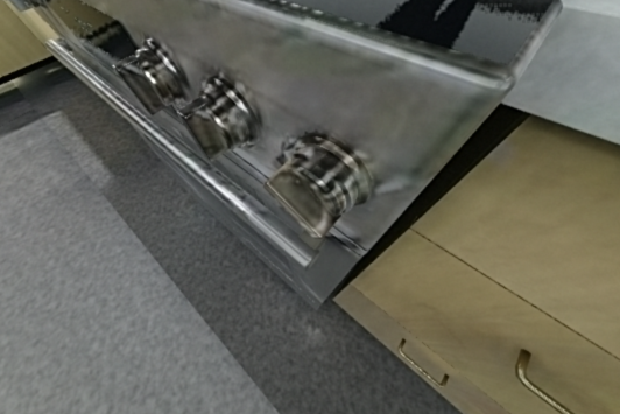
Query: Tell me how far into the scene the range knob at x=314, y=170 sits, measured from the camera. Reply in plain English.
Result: Close to 4.0 inches.
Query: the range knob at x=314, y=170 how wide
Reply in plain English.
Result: Just about 1.7 inches.
